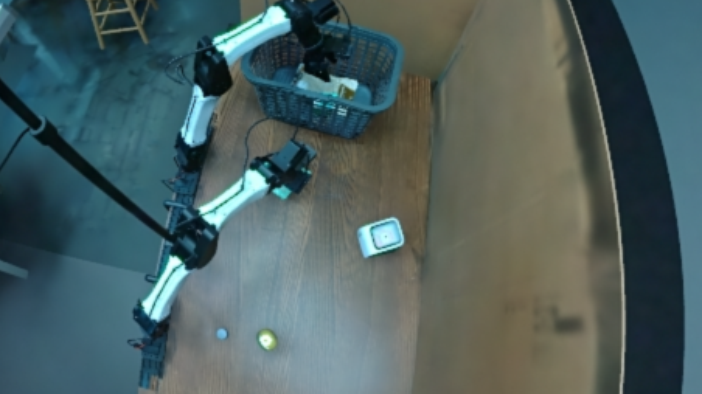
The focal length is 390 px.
The white box at x=375, y=242 is roughly 0.13 meters across.
The nearer to the camera, of the white box at x=375, y=242 and the grey plastic basket at x=286, y=73, is the white box.
